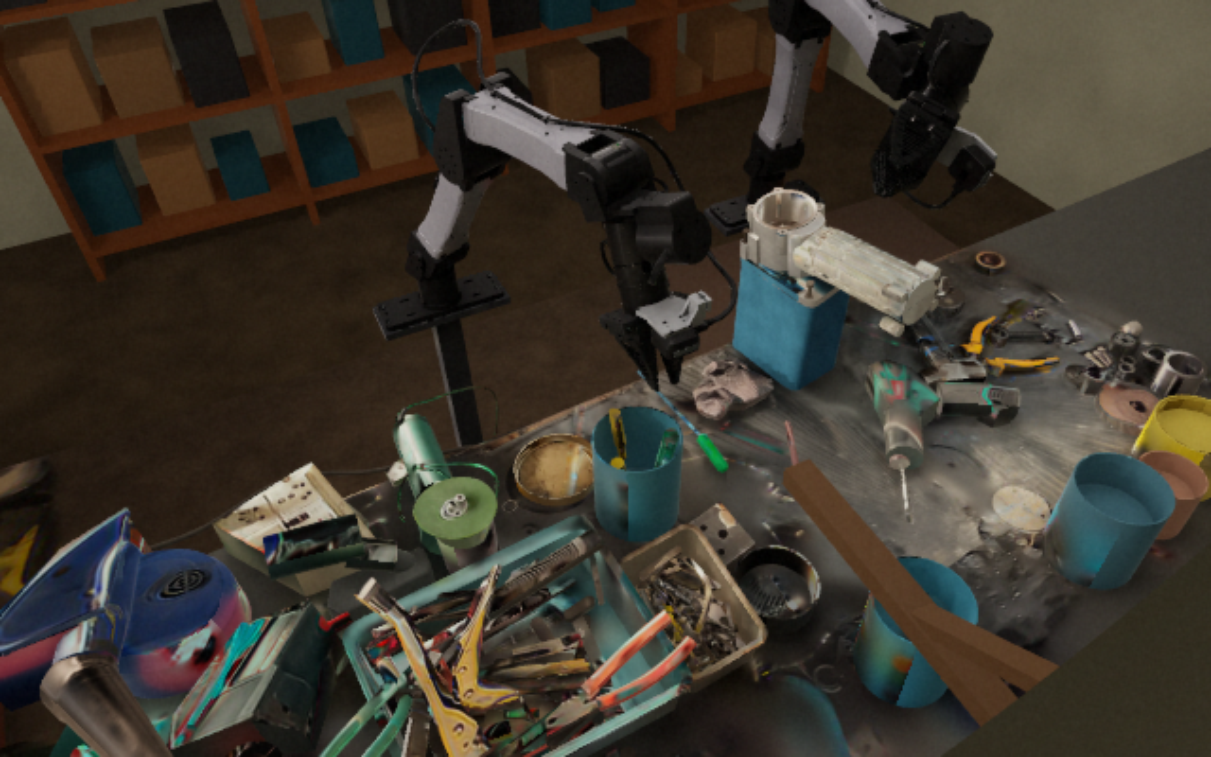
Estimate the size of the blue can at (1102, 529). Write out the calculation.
True size ≈ 15.8 cm
Edges: (1076, 583), (1138, 459)
Apparent size = √((1138 − 1076)² + (583 − 459)²) = 139 px
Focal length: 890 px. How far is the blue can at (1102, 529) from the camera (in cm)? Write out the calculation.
Depth = focal length × true size ÷ apparent size = 890 × 15.8 ÷ 139 = 101.2 cm
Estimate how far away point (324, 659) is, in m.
0.958
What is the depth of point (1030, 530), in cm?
109.8
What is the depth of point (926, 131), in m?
1.035
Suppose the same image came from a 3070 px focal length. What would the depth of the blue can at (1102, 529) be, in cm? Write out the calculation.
Depth = focal length × true size ÷ apparent size = 3070 × 15.8 ÷ 139 = 349.0 cm
